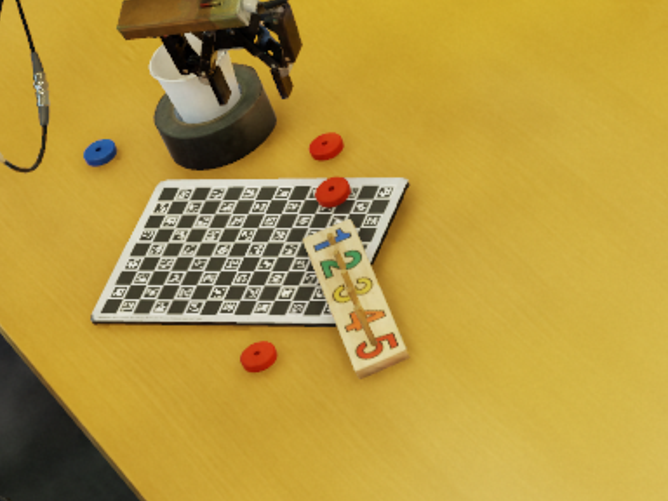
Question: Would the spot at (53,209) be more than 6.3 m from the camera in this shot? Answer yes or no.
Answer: no

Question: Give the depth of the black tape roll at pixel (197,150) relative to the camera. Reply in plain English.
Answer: The range from the camera to the black tape roll at pixel (197,150) is 3.79 m.

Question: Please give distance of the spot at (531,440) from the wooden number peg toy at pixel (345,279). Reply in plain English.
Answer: The 3D distance between the spot at (531,440) and the wooden number peg toy at pixel (345,279) comes to 0.31 m.

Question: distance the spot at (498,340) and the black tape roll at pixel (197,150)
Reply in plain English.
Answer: The vector from the spot at (498,340) to the black tape roll at pixel (197,150) has a length of 0.51 m.

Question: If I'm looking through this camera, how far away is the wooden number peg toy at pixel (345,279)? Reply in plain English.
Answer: Measured from the camera, the wooden number peg toy at pixel (345,279) is 3.50 m away.

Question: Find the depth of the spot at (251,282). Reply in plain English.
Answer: The camera sees the spot at (251,282) at a depth of 3.61 m.

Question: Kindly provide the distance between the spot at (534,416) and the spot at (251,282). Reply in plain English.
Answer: Measured point to point, the spot at (534,416) and the spot at (251,282) are 0.41 m apart.

